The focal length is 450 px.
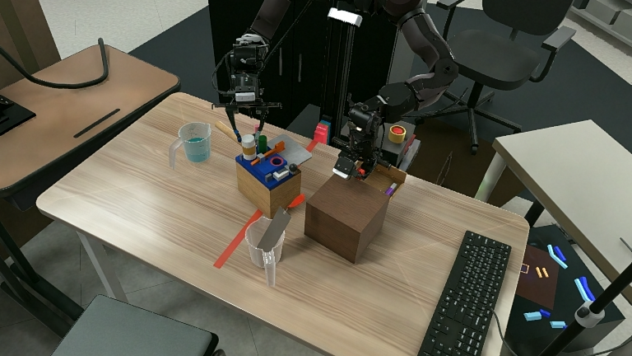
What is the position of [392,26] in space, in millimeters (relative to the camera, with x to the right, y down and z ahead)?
(294, -576, 1708)

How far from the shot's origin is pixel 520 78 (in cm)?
227.7

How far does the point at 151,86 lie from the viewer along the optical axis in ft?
5.138

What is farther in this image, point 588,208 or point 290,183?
point 588,208

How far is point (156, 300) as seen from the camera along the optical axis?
1.799 metres

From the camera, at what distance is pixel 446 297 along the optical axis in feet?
3.396

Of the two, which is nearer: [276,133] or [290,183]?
[290,183]

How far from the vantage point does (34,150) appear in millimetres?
1309

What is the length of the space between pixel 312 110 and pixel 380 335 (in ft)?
3.738

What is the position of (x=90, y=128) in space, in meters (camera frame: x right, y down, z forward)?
(-0.701, -0.155, 1.390)

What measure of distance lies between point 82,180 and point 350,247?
764 mm

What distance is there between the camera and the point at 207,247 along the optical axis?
3.639ft

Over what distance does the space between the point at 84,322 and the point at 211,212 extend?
1.555ft

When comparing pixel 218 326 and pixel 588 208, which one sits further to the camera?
pixel 218 326

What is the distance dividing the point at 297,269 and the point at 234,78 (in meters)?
0.485

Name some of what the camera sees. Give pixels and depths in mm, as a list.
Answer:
- light stand (589, 308): 997 mm
- clear measuring cup (271, 260): 1007 mm
- black keyboard (462, 334): 967 mm

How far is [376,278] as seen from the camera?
1077 millimetres

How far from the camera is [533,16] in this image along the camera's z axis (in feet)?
7.879
